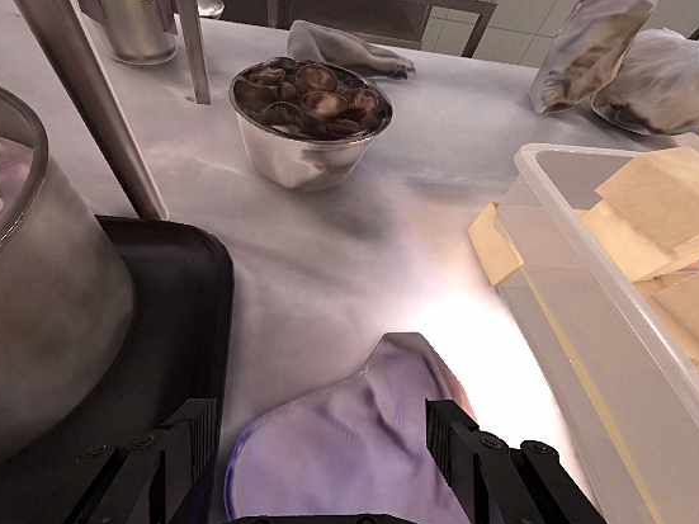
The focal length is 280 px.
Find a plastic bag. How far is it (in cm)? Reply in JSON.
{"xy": [585, 57], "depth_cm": 49.3}
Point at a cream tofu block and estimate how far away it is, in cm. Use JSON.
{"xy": [652, 190], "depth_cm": 22.7}
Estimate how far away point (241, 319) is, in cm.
24.3
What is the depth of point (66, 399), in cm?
16.3
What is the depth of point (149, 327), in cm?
22.4
